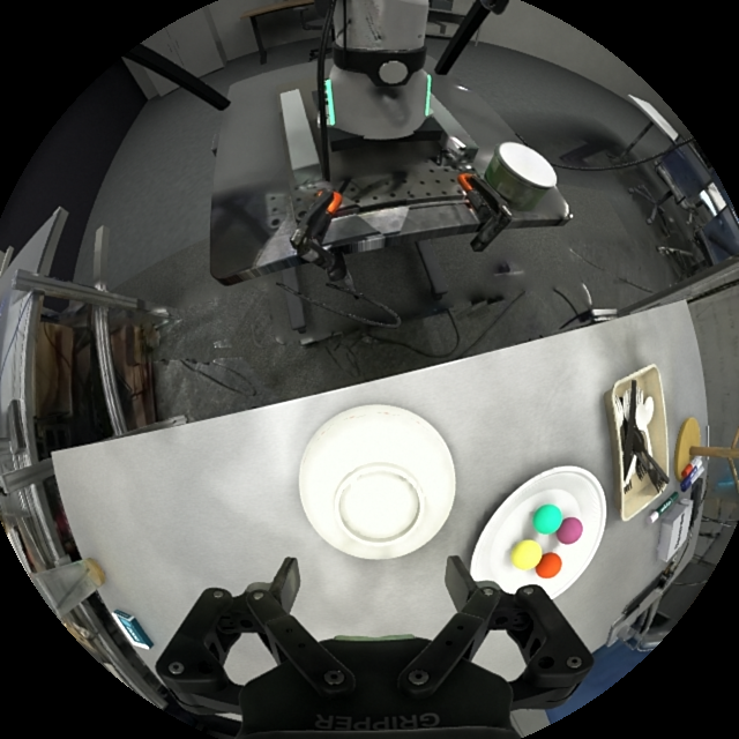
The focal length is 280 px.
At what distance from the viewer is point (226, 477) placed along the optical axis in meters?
0.287

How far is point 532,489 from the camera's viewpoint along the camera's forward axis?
0.273 metres

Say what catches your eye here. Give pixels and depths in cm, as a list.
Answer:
- white bowl (381, 489): 21.9 cm
- purple ball (569, 531): 24.2 cm
- green ball (549, 521): 24.3 cm

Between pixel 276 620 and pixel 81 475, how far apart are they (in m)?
0.552

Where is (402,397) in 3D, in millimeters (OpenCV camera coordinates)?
(36, 31, 301)

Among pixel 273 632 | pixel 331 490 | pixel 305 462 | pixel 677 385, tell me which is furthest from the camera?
pixel 677 385

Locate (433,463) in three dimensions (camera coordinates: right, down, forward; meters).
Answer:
(0.058, 0.085, 0.233)

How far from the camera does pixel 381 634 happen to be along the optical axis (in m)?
0.258

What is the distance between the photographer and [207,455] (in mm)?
291

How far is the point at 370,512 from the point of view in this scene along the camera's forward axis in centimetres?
21.6

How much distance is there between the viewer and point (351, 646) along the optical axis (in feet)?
0.204

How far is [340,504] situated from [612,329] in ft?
1.512

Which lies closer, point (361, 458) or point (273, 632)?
point (273, 632)

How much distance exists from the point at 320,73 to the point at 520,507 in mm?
556

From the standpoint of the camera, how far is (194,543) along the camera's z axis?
0.897 ft

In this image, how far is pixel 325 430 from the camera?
27.1 cm

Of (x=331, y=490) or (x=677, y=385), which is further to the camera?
(x=677, y=385)

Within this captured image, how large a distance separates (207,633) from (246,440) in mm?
255
